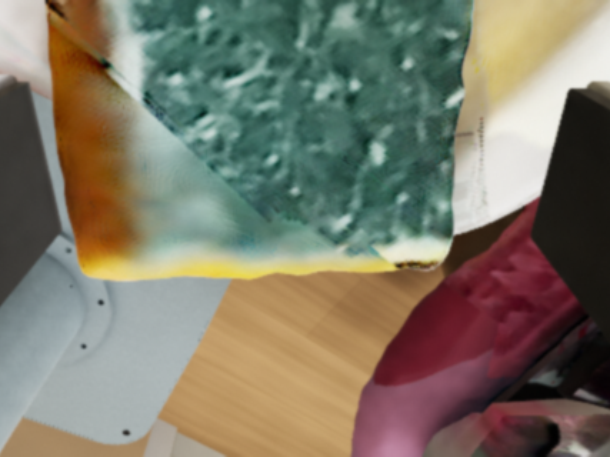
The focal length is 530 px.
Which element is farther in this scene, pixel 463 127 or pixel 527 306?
pixel 527 306

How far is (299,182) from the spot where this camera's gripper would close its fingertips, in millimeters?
12

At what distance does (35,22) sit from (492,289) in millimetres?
287

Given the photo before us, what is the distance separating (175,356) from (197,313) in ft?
0.291

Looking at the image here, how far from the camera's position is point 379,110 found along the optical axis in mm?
106

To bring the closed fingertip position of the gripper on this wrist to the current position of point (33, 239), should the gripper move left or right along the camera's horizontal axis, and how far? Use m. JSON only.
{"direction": "left", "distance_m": 0.045}

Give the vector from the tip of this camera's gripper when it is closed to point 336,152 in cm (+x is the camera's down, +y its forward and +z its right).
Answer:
(-0.4, 1.2, 0.8)

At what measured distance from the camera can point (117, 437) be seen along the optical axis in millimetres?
852

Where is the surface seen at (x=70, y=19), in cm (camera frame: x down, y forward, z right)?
(-3.6, 9.1, -4.1)

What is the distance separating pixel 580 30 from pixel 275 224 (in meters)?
0.080

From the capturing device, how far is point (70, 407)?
81.9 cm

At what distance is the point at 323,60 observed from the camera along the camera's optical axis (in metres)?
0.103

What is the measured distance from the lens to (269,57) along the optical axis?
0.100m

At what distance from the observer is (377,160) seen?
0.352 ft

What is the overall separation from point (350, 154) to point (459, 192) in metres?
0.043

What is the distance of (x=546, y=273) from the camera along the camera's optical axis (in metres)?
0.315

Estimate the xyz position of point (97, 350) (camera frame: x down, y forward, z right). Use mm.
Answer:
(178, 763, -302)

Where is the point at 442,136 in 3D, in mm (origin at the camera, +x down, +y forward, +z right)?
(-19, 108, 28)

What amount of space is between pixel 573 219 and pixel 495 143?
0.160 ft

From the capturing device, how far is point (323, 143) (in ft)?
0.345

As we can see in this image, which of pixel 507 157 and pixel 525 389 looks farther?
pixel 525 389

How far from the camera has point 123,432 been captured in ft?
2.774

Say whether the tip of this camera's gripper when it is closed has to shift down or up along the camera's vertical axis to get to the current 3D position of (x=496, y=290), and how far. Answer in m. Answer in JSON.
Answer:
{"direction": "down", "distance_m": 0.049}

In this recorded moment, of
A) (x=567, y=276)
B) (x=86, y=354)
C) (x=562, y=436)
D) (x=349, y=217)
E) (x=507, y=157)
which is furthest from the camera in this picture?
(x=86, y=354)

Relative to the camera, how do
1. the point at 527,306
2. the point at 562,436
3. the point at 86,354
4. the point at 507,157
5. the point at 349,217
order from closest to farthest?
the point at 349,217, the point at 507,157, the point at 562,436, the point at 527,306, the point at 86,354

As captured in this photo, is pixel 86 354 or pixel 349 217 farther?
pixel 86 354
